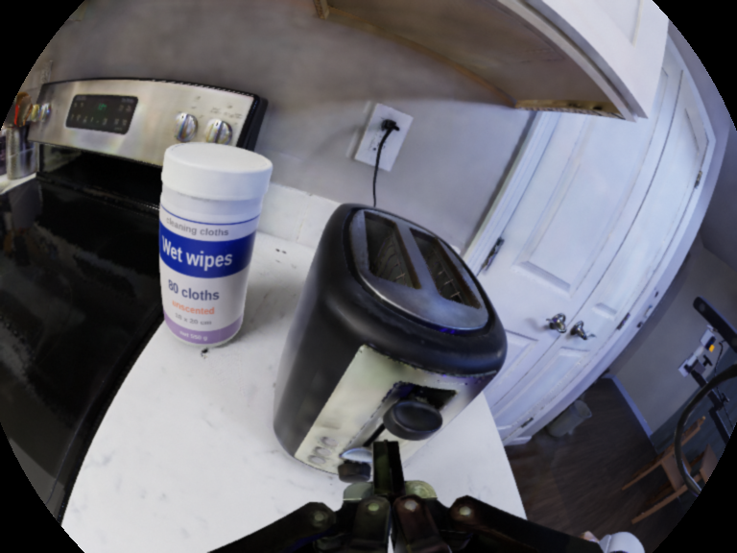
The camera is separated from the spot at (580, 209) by 0.57 meters.
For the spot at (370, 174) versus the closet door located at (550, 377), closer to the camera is the spot at (370, 174).
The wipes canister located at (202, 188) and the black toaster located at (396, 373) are 0.19 meters apart.
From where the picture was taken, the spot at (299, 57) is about 0.39 meters away.
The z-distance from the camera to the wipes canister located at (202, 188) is 0.18 meters.
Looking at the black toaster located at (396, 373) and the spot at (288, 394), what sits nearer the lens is the black toaster located at (396, 373).
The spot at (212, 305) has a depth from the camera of 0.25 meters.
